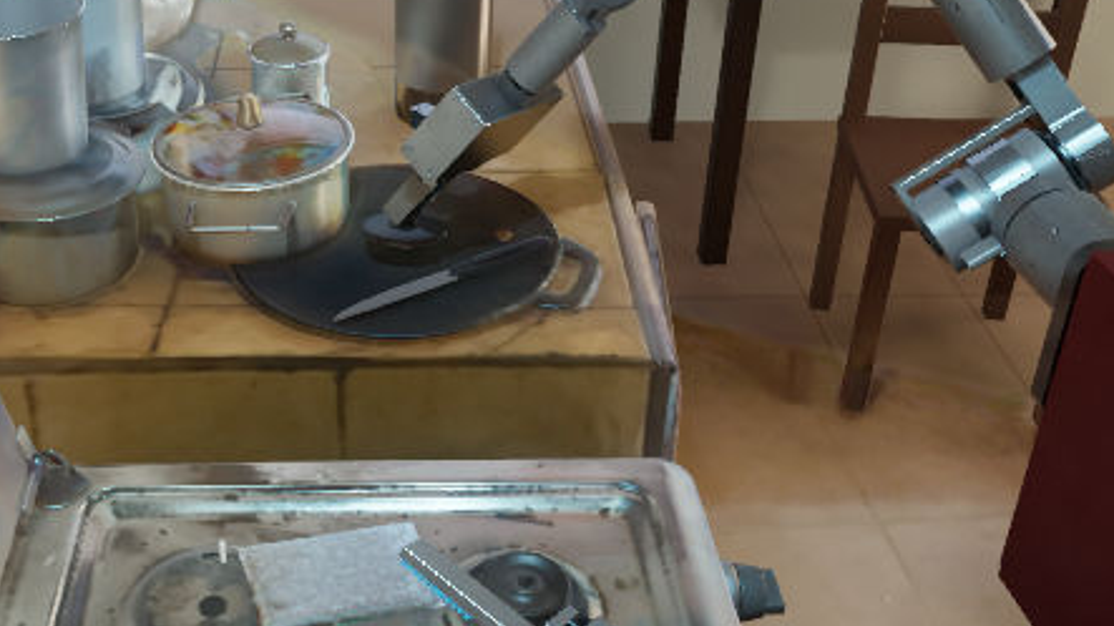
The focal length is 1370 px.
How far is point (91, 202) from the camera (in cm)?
123.0
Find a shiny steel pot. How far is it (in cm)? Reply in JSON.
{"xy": [3, 106], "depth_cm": 121.1}
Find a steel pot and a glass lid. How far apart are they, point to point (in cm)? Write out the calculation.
Steel pot: pixel (199, 217), depth ~ 127.5 cm
Glass lid: pixel (295, 126), depth ~ 131.5 cm
Offset in the image plane ~ 12.2 cm
Depth offset = 131.5 - 127.5 = 4.0 cm
Straight-line distance = sqrt(offset in the image plane**2 + depth offset**2) = sqrt(12.2**2 + 4.0**2) = 12.8 cm
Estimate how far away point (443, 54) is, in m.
1.52
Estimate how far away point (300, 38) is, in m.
1.51
